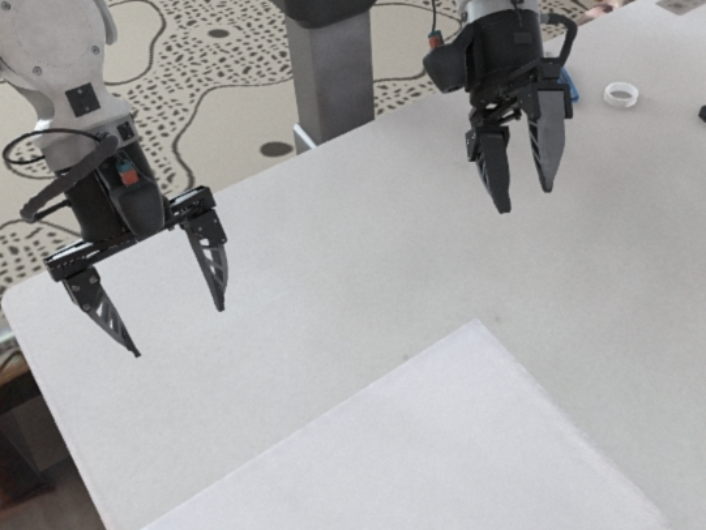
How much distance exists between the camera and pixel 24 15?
1.710ft

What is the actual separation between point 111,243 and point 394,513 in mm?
302

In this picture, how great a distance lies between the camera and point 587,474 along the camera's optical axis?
56.4 cm

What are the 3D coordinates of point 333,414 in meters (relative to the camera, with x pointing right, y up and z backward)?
(-0.016, -0.126, -0.624)

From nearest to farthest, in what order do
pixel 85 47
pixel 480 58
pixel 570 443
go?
pixel 85 47, pixel 570 443, pixel 480 58

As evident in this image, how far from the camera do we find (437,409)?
616 mm

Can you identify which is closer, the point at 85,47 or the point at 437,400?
the point at 85,47

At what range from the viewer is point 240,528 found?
1.841ft

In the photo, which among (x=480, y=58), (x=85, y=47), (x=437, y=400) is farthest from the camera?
(x=480, y=58)

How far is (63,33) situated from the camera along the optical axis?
0.535 meters

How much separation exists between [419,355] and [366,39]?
0.614m

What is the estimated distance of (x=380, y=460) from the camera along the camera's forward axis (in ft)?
1.931

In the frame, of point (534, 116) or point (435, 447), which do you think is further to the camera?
point (534, 116)

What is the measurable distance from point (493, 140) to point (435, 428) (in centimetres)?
31.5

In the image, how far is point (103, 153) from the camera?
1.698 feet

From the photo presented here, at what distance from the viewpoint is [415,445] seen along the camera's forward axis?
0.594m

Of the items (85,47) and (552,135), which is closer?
(85,47)

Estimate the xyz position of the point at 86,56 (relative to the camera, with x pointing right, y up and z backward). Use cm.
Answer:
(-19.0, 14.8, -54.6)

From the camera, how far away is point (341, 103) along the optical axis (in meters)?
1.165

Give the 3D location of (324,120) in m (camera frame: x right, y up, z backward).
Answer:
(-0.044, 0.222, -1.171)

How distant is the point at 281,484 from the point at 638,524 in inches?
10.58

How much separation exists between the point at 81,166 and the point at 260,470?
26.9cm

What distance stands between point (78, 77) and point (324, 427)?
0.327 metres
